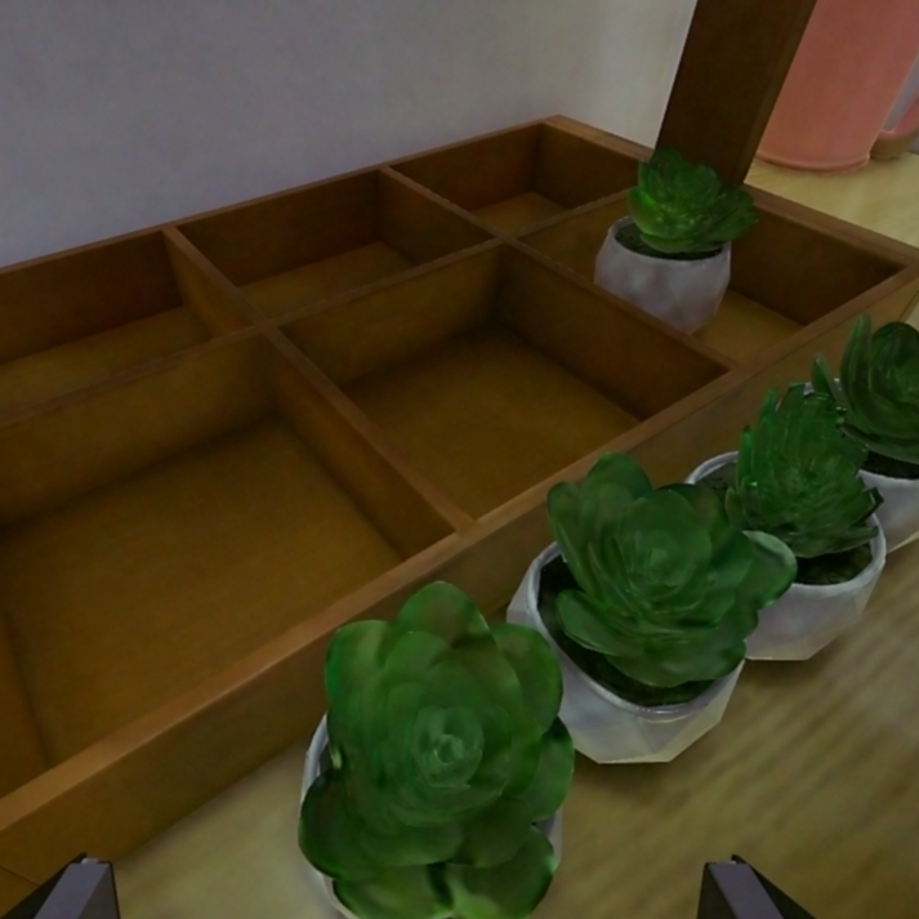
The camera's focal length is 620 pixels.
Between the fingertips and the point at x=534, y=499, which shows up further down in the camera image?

The fingertips.

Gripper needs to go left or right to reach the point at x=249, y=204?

left

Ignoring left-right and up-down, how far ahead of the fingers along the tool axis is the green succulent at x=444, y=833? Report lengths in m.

0.008

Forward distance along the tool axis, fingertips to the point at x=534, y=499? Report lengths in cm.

8.6

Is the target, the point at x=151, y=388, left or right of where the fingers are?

left

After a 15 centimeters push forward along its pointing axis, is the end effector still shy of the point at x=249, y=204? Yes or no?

Yes.

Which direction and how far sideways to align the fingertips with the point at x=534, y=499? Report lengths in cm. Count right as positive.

3.8

